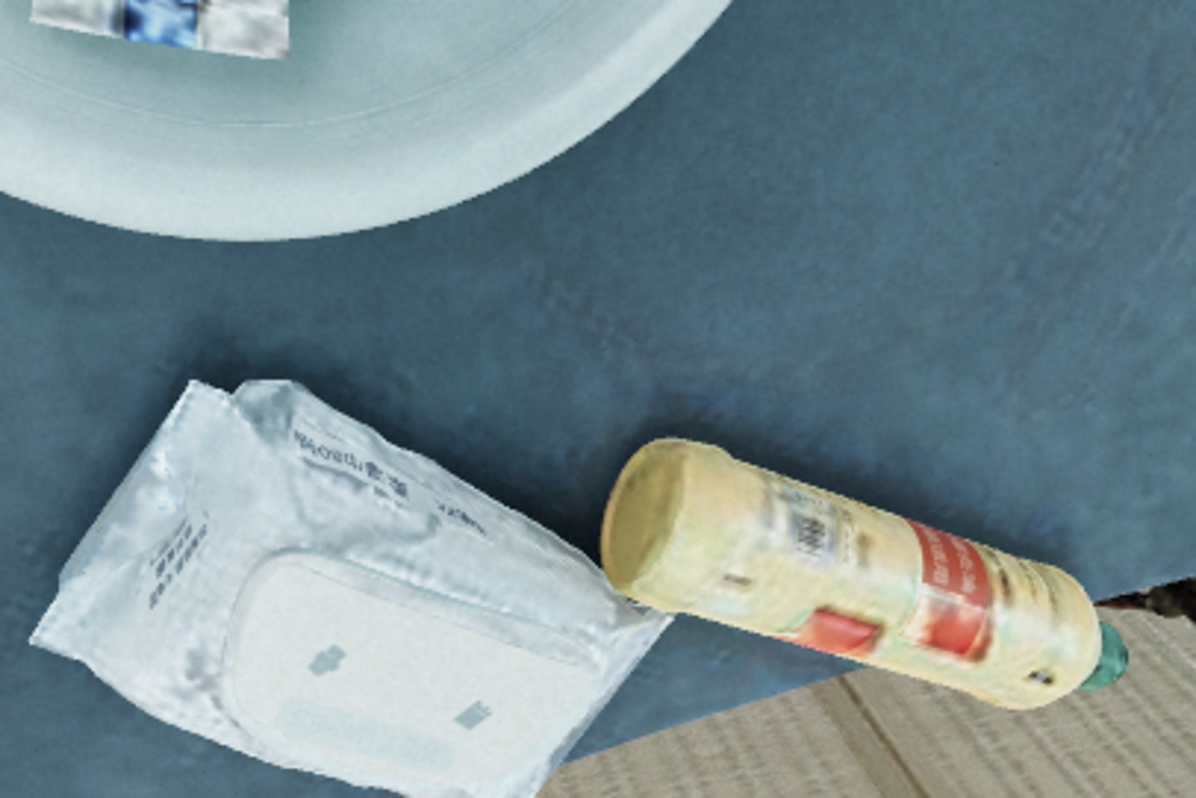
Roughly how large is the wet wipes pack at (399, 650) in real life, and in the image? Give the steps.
Real size ~ 17.1 cm
Edges: (119, 485), (568, 750)
Apparent size = sqrt((568 - 119)**2 + (750 - 485)**2) = 521 px
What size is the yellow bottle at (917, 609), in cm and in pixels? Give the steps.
Real size ~ 19.8 cm
Edges: (609, 500), (1092, 672)
Apparent size = sqrt((1092 - 609)**2 + (672 - 500)**2) = 513 px
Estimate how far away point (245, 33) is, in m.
0.304
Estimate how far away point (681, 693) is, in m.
0.539
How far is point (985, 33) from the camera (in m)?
0.410
